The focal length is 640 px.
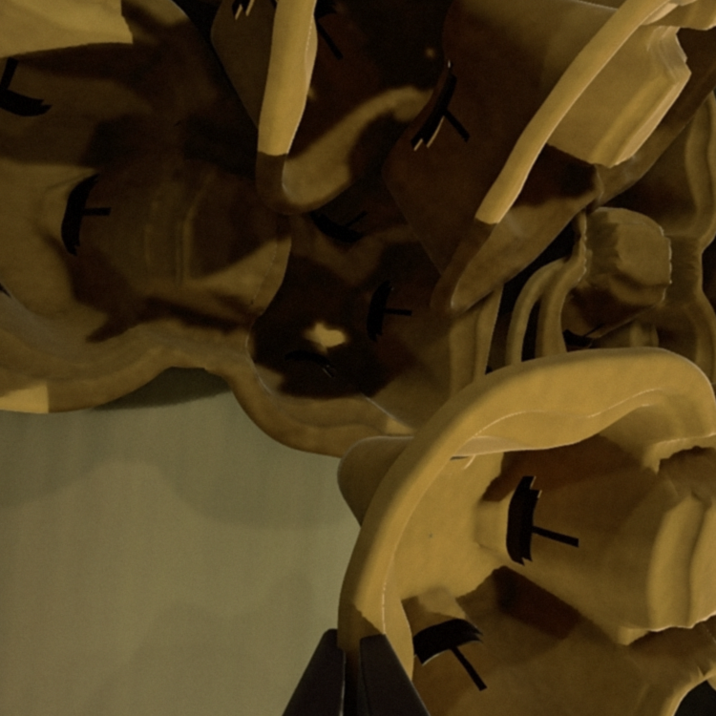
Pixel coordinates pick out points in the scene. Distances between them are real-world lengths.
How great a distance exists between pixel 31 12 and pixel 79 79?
0.079ft

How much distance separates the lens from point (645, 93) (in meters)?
0.20

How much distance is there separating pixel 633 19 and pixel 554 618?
0.14m

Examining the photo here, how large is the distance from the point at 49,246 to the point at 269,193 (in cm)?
7.7

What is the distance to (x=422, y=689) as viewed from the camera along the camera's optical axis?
15.0cm

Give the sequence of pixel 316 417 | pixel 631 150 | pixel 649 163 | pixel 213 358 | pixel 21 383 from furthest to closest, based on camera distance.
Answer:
pixel 649 163 → pixel 631 150 → pixel 316 417 → pixel 213 358 → pixel 21 383

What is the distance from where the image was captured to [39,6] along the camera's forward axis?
146mm

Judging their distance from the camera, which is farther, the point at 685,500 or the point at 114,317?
the point at 114,317

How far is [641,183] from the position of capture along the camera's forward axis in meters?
0.31

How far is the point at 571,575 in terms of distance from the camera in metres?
0.16

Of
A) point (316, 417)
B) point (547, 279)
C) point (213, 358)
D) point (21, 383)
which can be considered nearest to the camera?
point (21, 383)

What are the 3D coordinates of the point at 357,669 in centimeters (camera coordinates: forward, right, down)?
(9.7, 0.0, 4.7)

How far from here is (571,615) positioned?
17.1 centimetres

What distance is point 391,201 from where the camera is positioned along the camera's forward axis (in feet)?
0.72

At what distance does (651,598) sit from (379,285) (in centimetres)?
14.5

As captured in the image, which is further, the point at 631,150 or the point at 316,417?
the point at 631,150

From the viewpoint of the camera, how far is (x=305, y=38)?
11.4 centimetres

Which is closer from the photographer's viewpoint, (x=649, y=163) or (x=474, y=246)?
(x=474, y=246)

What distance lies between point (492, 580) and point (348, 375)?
10.0 cm

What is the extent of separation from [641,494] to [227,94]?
5.73 inches

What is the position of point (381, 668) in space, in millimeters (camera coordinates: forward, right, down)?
(87, 3, 42)

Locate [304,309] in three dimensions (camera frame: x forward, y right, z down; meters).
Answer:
(0.238, -0.020, -0.018)

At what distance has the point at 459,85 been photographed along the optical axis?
16.5 centimetres
